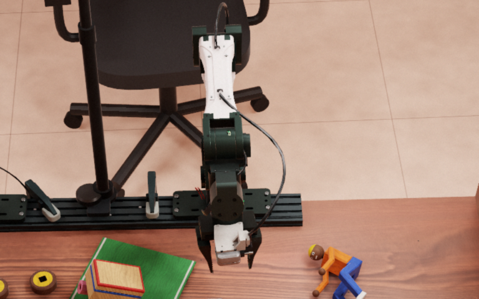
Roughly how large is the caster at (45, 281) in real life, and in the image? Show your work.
Physical span ≈ 5.2 cm
Opposite edges: (29, 285), (56, 279)
Apparent span = √((56 - 29)² + (285 - 279)²) = 28 px
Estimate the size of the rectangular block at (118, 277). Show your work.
Physical span ≈ 9.8 cm
Opposite edges: (92, 273), (143, 281)
Apparent span = √((143 - 92)² + (281 - 273)²) = 52 px
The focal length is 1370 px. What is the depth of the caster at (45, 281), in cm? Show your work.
Depth = focal length × physical span / apparent span = 1370 × 5.2 / 28 = 254.4 cm
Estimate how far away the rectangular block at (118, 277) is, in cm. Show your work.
Depth = focal length × physical span / apparent span = 1370 × 9.8 / 52 = 258.2 cm
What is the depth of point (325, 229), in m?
2.78
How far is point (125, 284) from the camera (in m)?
2.56
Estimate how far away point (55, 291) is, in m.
2.67
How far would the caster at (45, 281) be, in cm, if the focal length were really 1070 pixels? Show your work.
Depth = focal length × physical span / apparent span = 1070 × 5.2 / 28 = 198.7 cm
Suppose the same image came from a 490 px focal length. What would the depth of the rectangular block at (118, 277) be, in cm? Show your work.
Depth = focal length × physical span / apparent span = 490 × 9.8 / 52 = 92.3 cm
